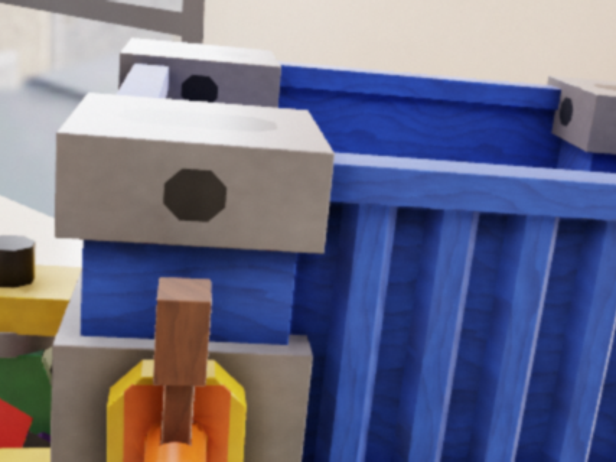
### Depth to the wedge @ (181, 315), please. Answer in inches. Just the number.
7.9

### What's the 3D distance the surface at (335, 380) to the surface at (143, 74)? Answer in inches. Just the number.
6.1

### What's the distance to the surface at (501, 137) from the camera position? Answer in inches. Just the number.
17.4

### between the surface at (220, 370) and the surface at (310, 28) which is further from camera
surface at (310, 28)

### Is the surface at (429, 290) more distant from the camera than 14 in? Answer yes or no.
No.

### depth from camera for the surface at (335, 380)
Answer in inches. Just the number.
9.8

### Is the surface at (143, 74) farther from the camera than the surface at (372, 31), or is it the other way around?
surface at (372, 31)

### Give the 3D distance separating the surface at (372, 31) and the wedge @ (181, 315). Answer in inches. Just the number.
38.8

